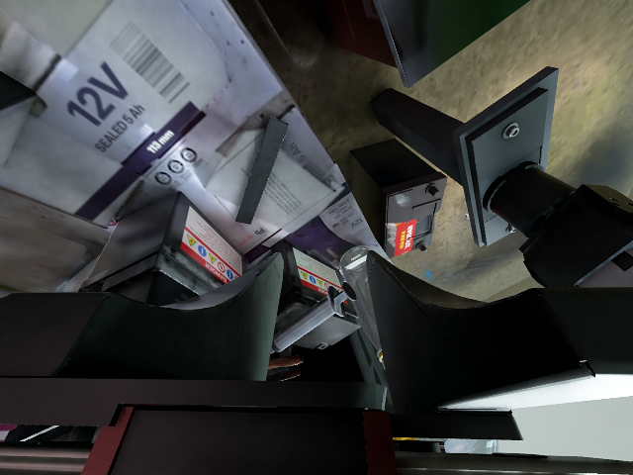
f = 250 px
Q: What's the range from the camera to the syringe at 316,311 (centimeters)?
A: 22.9cm
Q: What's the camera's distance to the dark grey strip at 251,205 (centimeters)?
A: 24.2cm
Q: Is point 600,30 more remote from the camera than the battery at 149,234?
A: yep
